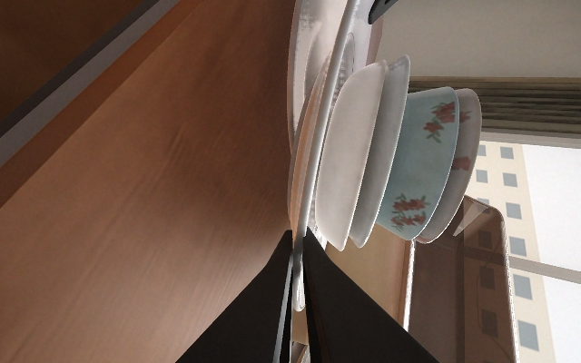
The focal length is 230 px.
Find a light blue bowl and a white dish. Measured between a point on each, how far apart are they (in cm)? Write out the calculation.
Light blue bowl: at (428, 234), depth ≈ 15.1 cm
White dish: at (342, 183), depth ≈ 13.1 cm
Gap across the image ≈ 6.9 cm
Depth gap = 15.1 − 13.1 = 2.0 cm
Straight-line distance = √(gap across the image² + depth gap²) = √(6.9² + 2.0²) = 7.2 cm
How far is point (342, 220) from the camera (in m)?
0.14
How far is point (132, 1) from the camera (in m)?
0.82
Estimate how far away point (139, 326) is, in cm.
11.3
